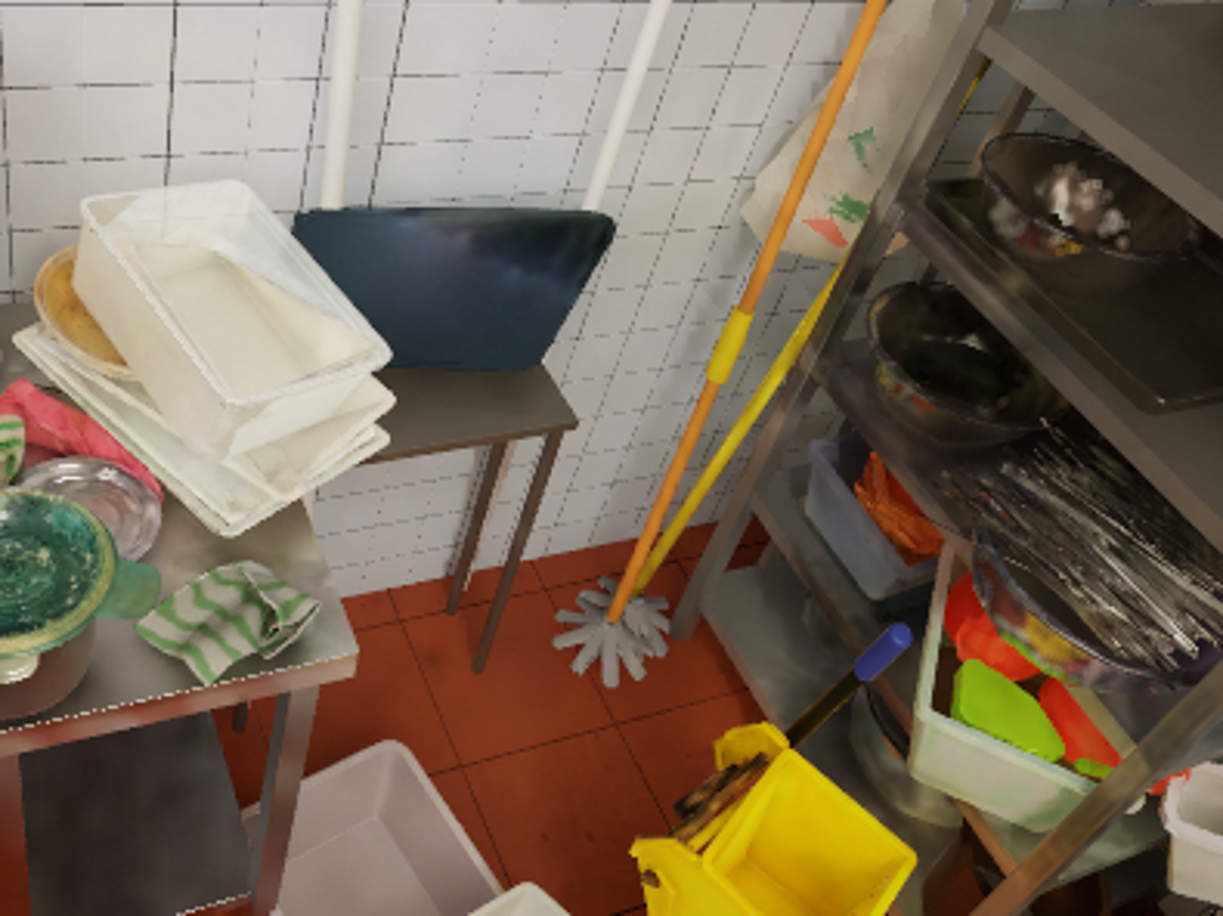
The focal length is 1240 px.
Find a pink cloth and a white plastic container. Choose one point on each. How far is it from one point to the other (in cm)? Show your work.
Pink cloth: at (60, 431), depth ≈ 137.2 cm
White plastic container: at (221, 205), depth ≈ 149.7 cm
Gap in the image plane ≈ 30.5 cm
Depth gap = 149.7 - 137.2 = 12.5 cm
Distance = √(gap in the image plane² + depth gap²) = √(30.5² + 12.5²) = 33.0 cm
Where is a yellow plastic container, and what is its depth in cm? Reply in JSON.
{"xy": [775, 849], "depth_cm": 162.0}
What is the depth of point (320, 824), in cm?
190.3
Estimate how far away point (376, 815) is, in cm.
198.6
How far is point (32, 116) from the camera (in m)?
1.409
